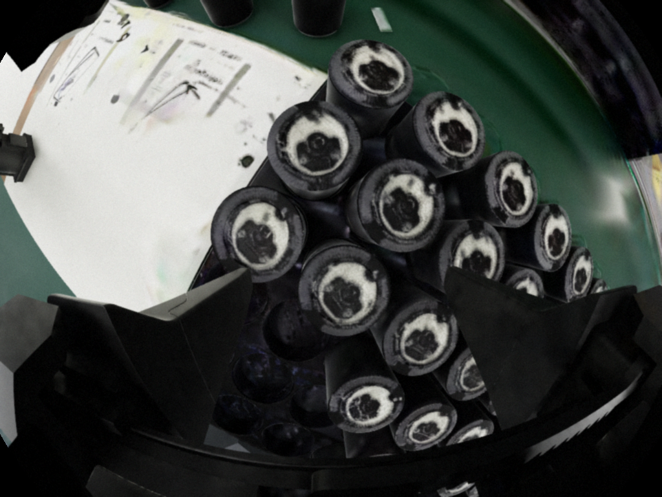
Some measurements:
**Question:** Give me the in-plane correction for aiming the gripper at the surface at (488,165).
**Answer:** Right by 109 millimeters / up by 51 millimeters

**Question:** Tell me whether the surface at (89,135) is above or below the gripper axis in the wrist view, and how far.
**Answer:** Up by 114 millimeters

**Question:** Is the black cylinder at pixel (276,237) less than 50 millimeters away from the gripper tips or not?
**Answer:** Nope

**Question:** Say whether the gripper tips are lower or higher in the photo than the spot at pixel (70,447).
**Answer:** Higher

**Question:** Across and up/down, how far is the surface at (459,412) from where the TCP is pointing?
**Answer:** Right by 124 millimeters / down by 179 millimeters

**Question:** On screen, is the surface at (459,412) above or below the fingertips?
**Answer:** Below

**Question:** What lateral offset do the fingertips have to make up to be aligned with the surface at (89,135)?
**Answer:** Left by 336 millimeters

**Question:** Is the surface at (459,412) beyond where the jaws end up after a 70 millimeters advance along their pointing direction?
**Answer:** Nope

